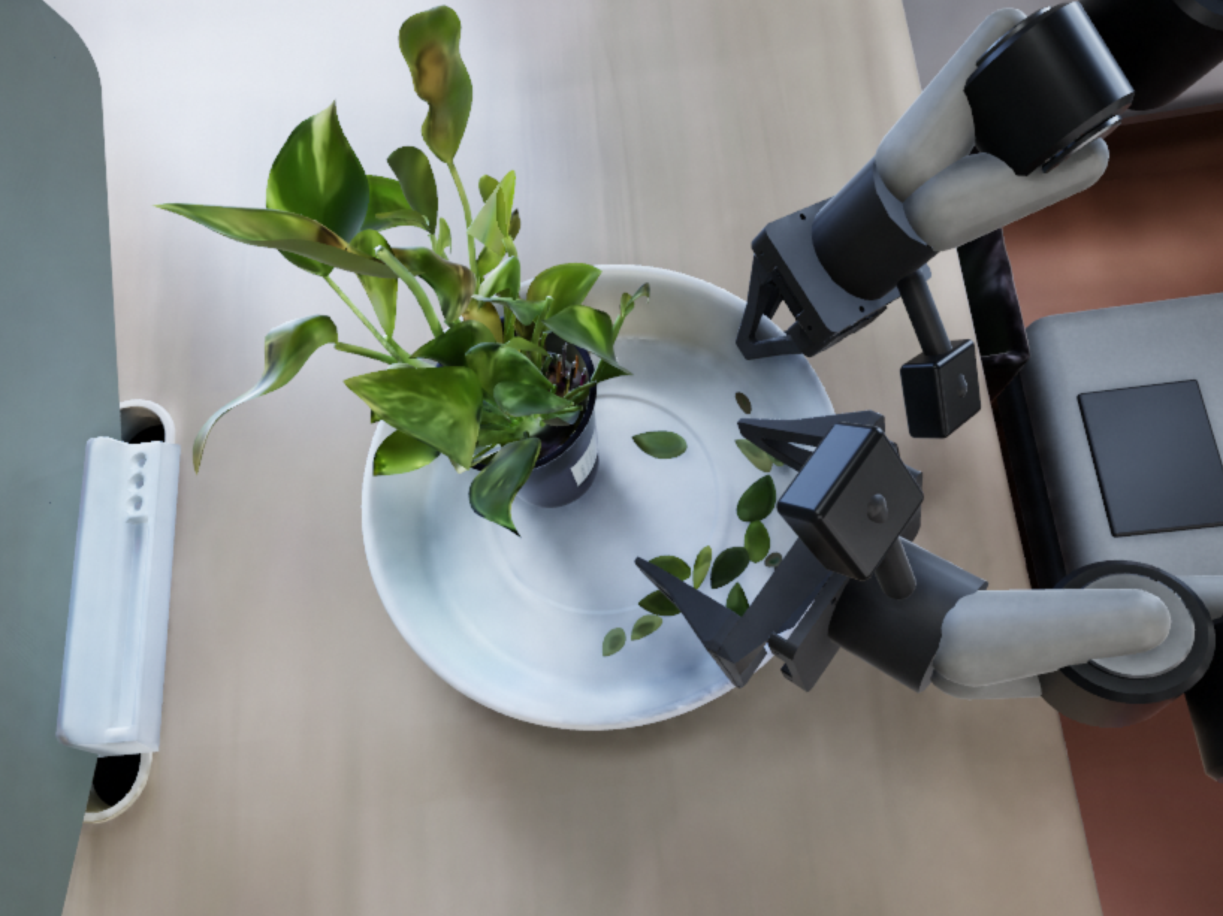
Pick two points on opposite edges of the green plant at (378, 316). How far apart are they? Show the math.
True size ≈ 19.1 cm
Endpoints: (272, 167), (511, 503)
Size in the image = √((511 - 272)² + (503 - 167)²) = 412 px
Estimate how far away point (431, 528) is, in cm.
51.6
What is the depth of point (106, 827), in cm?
49.8
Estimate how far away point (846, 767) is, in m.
0.455
